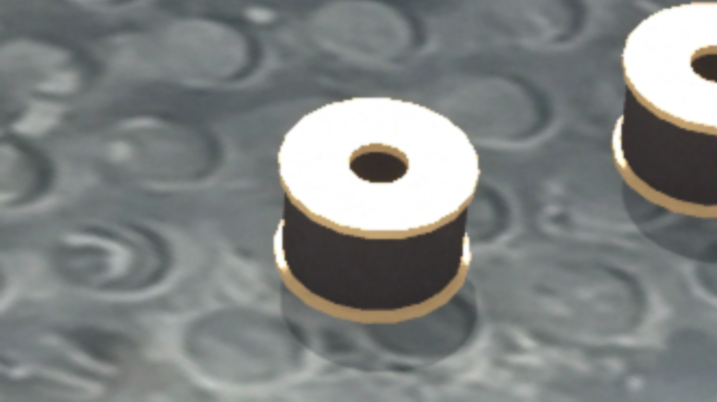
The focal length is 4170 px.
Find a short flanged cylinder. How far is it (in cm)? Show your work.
Position in the image: (350, 220)
Opposite edges: (369, 323), (381, 97)
Span in the image = √((381 - 369)² + (323 - 97)²) = 226 px
True span ≈ 3.1 cm
Depth = focal length · true span / span in the image = 4170 · 3.1 / 226 = 57.2 cm
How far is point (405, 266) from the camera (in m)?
0.538
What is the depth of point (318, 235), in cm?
53.7
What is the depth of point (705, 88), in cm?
55.9
